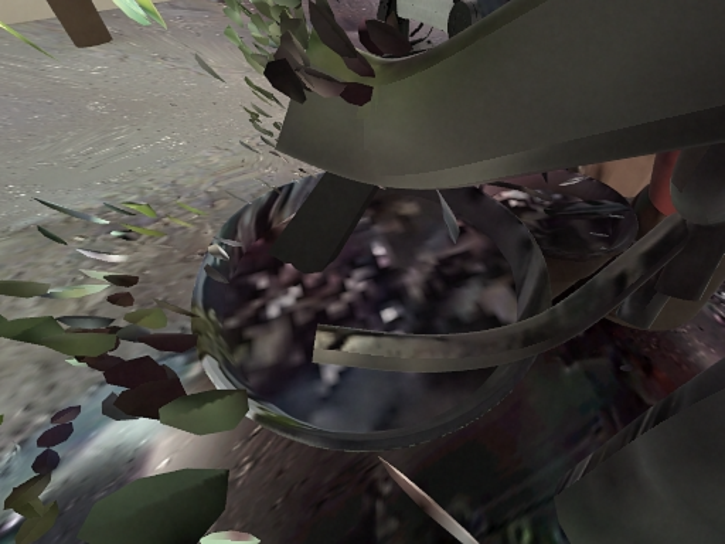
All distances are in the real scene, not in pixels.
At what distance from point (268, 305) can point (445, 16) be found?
59.6 centimetres

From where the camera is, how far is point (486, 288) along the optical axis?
1.215 ft

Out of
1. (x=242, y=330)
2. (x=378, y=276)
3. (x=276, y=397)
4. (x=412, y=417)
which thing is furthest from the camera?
(x=378, y=276)

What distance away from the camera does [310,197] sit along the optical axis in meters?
0.439

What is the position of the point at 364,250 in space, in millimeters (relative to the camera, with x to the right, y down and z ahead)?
(3, -30, 433)

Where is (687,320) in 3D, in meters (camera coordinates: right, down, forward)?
(0.522, 0.079, 0.502)

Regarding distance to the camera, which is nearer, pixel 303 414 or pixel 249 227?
pixel 303 414

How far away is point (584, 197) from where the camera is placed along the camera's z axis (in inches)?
19.56

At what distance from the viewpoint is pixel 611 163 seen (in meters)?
0.745

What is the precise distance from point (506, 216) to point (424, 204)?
0.127 metres

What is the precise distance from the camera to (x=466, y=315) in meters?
0.353

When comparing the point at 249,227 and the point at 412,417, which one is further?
the point at 249,227

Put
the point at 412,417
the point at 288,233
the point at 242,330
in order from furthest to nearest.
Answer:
the point at 288,233 → the point at 242,330 → the point at 412,417

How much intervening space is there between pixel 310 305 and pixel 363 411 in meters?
0.142

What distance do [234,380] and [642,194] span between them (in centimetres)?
60.6

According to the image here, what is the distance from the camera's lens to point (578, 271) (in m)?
0.405

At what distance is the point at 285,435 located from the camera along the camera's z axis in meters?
0.251

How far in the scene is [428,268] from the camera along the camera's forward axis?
15.91 inches

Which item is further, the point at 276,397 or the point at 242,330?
the point at 242,330

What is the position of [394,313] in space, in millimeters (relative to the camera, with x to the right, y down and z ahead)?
(37, 48, 360)

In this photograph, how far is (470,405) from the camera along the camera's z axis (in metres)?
0.262

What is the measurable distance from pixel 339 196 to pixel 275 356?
8.65 inches

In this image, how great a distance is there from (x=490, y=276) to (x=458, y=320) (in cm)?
8.0
